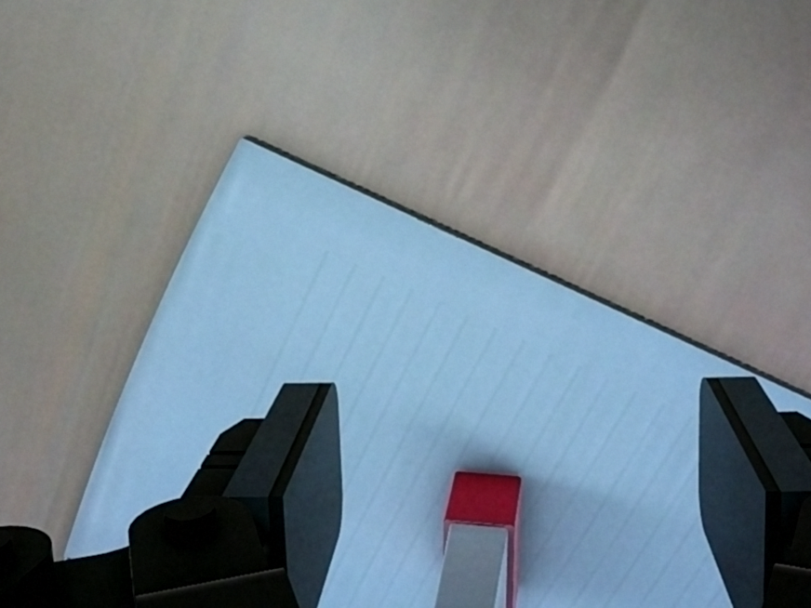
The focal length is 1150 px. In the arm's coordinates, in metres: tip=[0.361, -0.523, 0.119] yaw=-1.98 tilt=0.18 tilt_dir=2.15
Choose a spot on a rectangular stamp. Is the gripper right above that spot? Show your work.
Rectangular stamp: pixel (493, 583)
Where the gripper would land: (564, 144)
Error right in the picture ≈ -0.016 m
Error up in the picture ≈ -0.094 m
Picture right, in the arm's axes = (cos(yaw), sin(yaw)) = (cos(-1.98), sin(-1.98)) = (-0.398, -0.917)
Picture up, in the arm's axes = (-sin(yaw), cos(yaw)) = (0.917, -0.398)
Move = error right × picture right + error up × picture up = -0.016 × (-0.398, -0.917) + (-0.094) × (0.917, -0.398) = (-0.080, 0.052) m
New position = tip + move = (0.361, -0.523) + (-0.080, 0.052) = (0.281, -0.471) m
Length of the move = √((-0.080)² + 0.052²) = 0.095 m
Lined up (within 0.02 m)? 0.095 ≥ 0.02, so no
